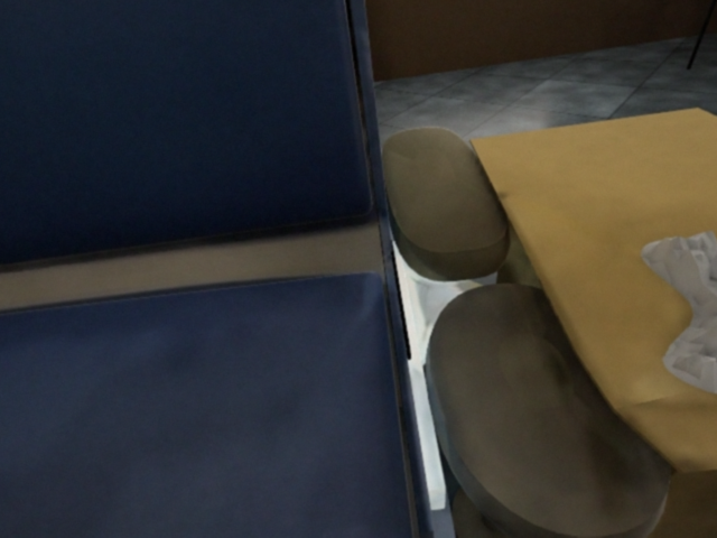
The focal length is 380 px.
Q1. Need depth of point 716,450 from the camera.
a. 18.5 inches
b. 10.5 inches
A1. b

Q2. Distance of point 74,55 from the lens?
a. 4.1 inches
b. 14.5 inches
c. 7.7 inches
d. 2.1 inches
A2. b

Q3. Checking: how far is point 28,33 from my camera right now?
a. 26.1 inches
b. 14.1 inches
c. 7.7 inches
d. 48.2 inches
A3. b

Q4. distance from camera to point 648,461?
a. 18.1 inches
b. 9.0 inches
c. 25.7 inches
d. 12.7 inches
A4. d

